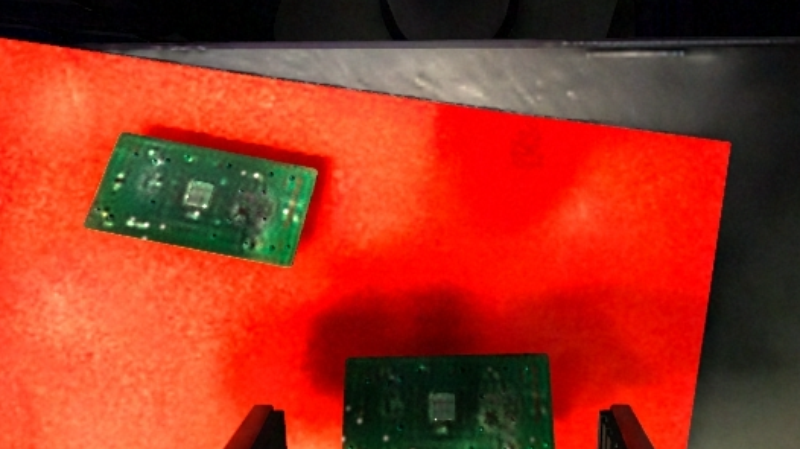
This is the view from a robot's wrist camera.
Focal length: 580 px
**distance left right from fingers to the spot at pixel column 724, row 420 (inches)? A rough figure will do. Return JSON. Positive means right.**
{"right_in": 3}

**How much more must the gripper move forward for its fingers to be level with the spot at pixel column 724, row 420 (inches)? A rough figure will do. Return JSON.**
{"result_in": 1}

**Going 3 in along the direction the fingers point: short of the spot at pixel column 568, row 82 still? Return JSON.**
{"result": false}

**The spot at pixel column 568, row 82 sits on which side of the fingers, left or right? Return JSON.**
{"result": "right"}

